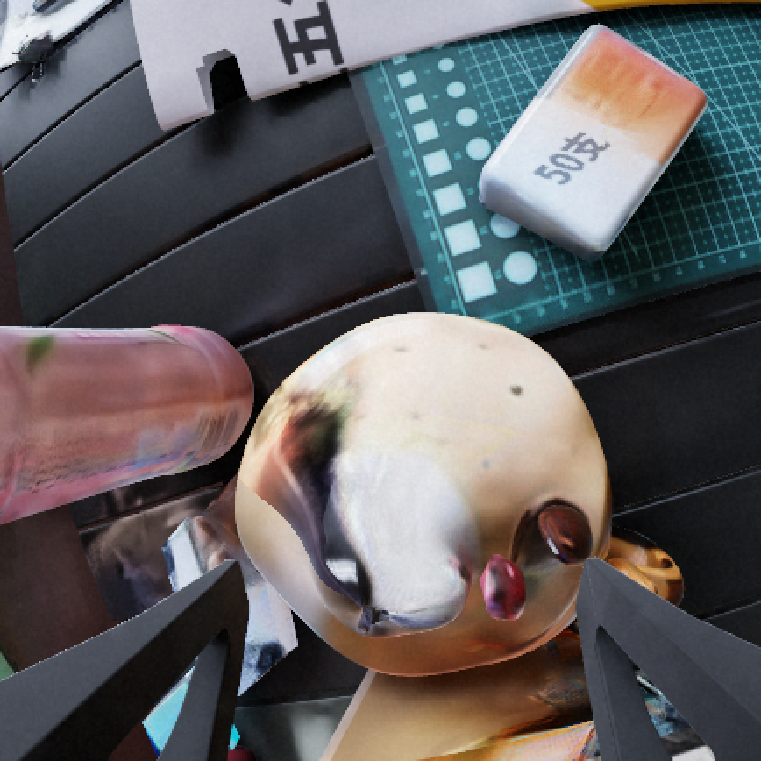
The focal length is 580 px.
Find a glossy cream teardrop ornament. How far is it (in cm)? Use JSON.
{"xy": [397, 551], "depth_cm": 10.3}
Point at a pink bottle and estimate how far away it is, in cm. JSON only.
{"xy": [28, 446], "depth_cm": 12.3}
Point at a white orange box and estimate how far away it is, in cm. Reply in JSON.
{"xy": [583, 114], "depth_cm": 17.4}
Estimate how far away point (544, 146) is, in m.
0.179
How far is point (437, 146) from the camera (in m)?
0.214
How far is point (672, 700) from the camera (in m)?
0.072
